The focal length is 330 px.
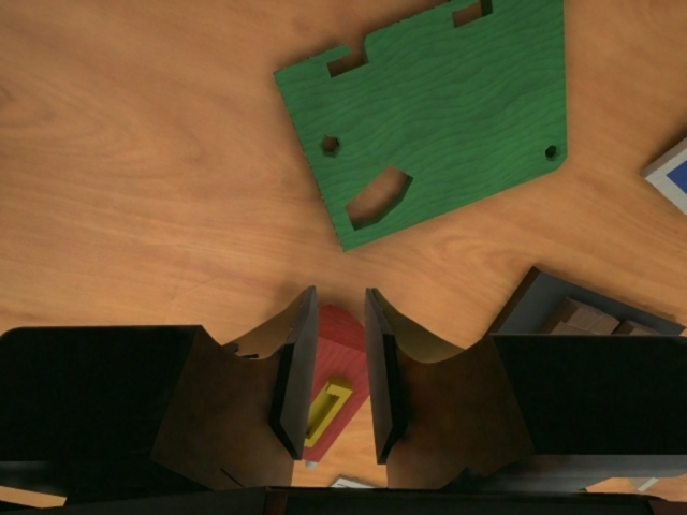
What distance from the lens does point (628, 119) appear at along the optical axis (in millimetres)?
197

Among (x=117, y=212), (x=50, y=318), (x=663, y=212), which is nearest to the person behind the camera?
(x=117, y=212)

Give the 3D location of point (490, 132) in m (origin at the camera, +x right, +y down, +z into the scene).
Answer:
(0.079, -0.068, 0.178)

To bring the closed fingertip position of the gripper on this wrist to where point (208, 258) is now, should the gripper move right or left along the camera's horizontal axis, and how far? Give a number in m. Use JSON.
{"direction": "left", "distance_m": 0.080}

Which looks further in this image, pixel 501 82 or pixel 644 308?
pixel 644 308

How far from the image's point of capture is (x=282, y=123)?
172 millimetres

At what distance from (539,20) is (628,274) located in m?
0.199

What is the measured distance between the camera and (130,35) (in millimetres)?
148

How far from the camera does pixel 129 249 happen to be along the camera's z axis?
18.9 cm

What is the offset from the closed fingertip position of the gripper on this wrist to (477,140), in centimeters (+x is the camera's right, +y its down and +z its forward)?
(7.4, -7.5, 3.7)

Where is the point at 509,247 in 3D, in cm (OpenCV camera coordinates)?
(11.3, -0.7, 22.5)

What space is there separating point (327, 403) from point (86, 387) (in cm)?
19.8

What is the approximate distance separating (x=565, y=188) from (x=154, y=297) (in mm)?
269

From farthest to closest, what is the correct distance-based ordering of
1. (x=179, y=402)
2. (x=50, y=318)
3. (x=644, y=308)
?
1. (x=644, y=308)
2. (x=50, y=318)
3. (x=179, y=402)

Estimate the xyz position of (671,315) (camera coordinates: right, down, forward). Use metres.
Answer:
(0.276, 0.049, 0.278)

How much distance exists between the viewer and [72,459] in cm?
2.4

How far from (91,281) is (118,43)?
129mm

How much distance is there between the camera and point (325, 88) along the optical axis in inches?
6.23

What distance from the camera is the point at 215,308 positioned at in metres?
0.214

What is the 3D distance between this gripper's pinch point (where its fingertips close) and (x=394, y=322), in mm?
49

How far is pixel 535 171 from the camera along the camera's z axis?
0.192 meters

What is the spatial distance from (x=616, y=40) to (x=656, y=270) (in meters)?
0.175

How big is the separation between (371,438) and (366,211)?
0.210m

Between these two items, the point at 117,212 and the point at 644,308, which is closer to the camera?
the point at 117,212

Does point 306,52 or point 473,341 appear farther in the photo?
point 473,341

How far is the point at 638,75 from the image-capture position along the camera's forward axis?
0.613 ft

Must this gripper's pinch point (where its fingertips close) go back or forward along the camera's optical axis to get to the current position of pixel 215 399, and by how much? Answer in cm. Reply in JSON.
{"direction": "back", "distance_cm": 10.5}
